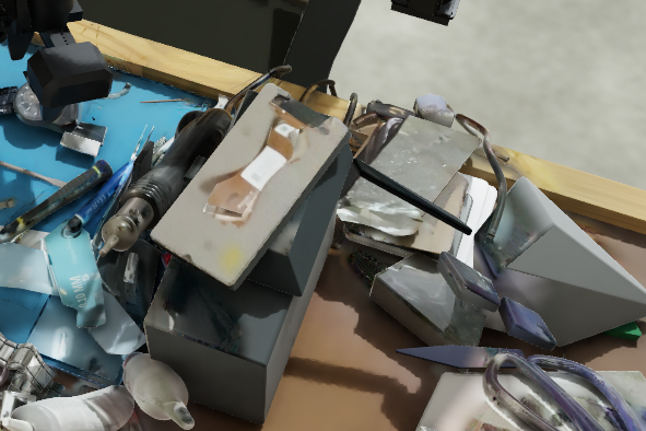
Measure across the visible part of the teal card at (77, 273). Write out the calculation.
True size ≈ 3.9 cm
Edges: (54, 280), (98, 268)
Size in the image = √((98 - 54)² + (280 - 268)²) = 46 px
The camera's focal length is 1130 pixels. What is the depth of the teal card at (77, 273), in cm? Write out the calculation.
Depth = focal length · true size / size in the image = 1130 · 3.9 / 46 = 95.8 cm
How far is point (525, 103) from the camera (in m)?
2.045
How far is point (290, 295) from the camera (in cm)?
84.1
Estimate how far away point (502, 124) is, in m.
2.021
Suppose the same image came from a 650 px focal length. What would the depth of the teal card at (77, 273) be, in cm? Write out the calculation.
Depth = focal length · true size / size in the image = 650 · 3.9 / 46 = 55.1 cm
